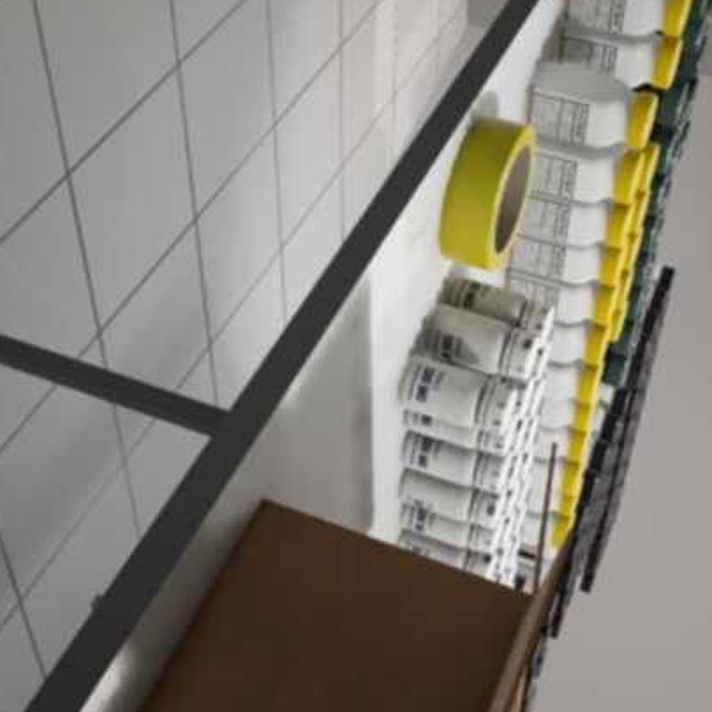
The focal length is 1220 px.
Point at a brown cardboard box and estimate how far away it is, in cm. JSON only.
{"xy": [342, 709], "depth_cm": 57.1}
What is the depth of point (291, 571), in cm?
62.4
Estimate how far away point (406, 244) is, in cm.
78.5
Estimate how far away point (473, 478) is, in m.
0.914
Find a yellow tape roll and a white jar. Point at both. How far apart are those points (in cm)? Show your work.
Yellow tape roll: pixel (497, 145), depth ≈ 83.6 cm
White jar: pixel (432, 376), depth ≈ 85.7 cm
Gap in the image plane ≈ 16.5 cm
Depth gap = 85.7 − 83.6 = 2.1 cm
Total distance = √(gap in the image plane² + depth gap²) = √(16.5² + 2.1²) = 16.6 cm
